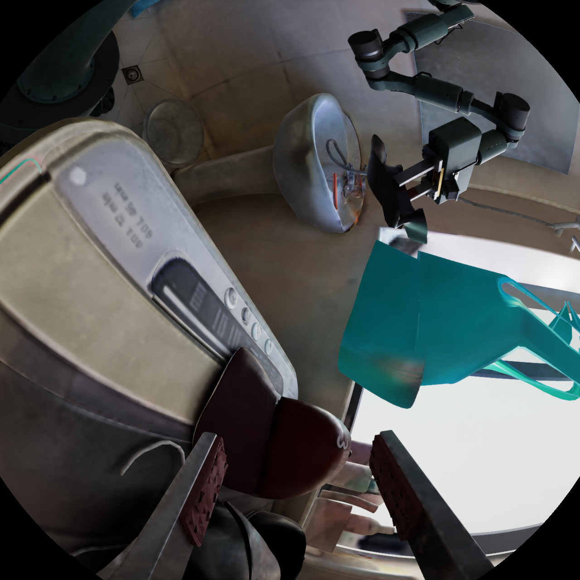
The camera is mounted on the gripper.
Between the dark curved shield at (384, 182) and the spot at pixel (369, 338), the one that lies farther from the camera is the spot at pixel (369, 338).
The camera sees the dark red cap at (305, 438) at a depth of 19.4 centimetres.
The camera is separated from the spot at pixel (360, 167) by 93.0 centimetres.
